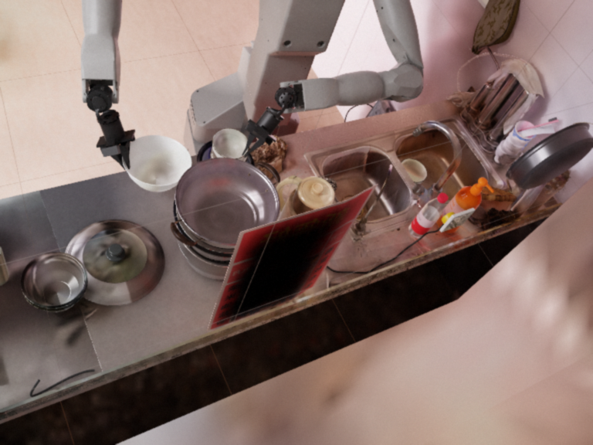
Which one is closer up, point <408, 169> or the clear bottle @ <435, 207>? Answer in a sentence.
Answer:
Measured from the camera, the closer of point <408, 169> and the clear bottle @ <435, 207> is the clear bottle @ <435, 207>.
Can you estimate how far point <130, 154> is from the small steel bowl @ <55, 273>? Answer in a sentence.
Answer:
A straight line from the small steel bowl @ <55, 273> to point <130, 154> would be 0.4 meters long.
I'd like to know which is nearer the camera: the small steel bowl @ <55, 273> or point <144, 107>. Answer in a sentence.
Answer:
Out of the small steel bowl @ <55, 273> and point <144, 107>, closest to the camera is the small steel bowl @ <55, 273>.
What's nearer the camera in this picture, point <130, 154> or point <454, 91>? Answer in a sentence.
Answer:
Checking point <130, 154> against point <454, 91>, the one with less depth is point <130, 154>.
